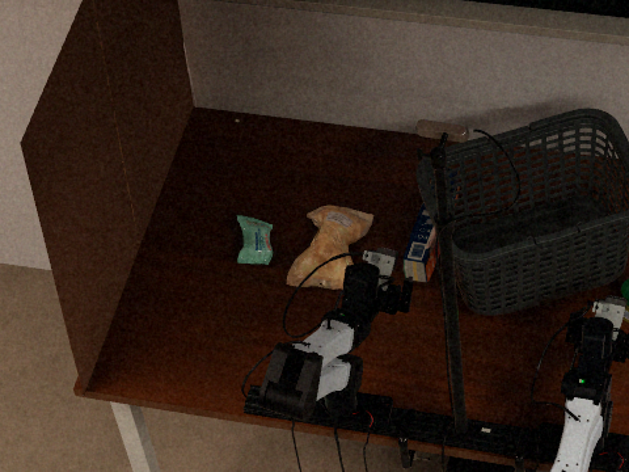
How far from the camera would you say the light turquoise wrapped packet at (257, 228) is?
around 14.2 ft
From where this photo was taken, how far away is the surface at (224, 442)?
around 16.2 ft
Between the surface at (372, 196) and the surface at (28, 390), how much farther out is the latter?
around 2.2 ft
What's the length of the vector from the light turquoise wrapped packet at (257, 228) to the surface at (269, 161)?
around 0.8 ft
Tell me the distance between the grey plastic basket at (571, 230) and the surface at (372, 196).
around 2.0 ft
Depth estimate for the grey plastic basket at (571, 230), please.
around 12.9 ft
